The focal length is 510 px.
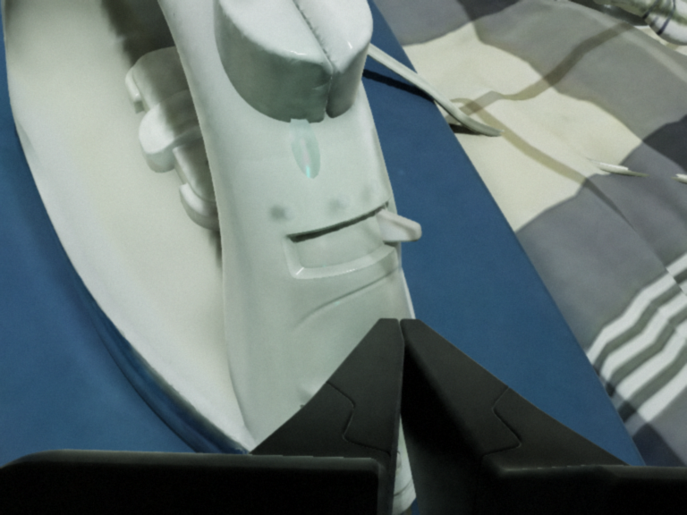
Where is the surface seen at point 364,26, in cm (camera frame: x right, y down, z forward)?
(0.4, -4.1, 9.0)

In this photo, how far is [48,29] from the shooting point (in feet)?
0.58

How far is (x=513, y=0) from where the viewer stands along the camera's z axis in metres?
0.40

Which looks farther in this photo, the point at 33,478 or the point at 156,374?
the point at 156,374

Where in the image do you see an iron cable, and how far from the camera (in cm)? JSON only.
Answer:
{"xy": [456, 115], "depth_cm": 28.7}

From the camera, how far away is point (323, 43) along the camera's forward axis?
89 mm

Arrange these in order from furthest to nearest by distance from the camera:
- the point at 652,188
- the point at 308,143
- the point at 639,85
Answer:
the point at 639,85 → the point at 652,188 → the point at 308,143

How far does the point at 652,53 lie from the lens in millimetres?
353

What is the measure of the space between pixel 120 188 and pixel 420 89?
0.18m

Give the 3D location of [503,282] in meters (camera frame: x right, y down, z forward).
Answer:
(0.068, 0.010, 0.219)

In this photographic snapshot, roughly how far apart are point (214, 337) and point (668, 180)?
0.27 m

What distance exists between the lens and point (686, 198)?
285mm

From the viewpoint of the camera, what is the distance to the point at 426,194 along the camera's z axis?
0.24 metres

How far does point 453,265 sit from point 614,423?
85mm

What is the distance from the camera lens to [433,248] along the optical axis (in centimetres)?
22.3

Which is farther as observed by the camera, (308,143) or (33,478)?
(308,143)

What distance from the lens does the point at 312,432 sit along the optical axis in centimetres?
6.0

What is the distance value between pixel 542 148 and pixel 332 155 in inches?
9.10
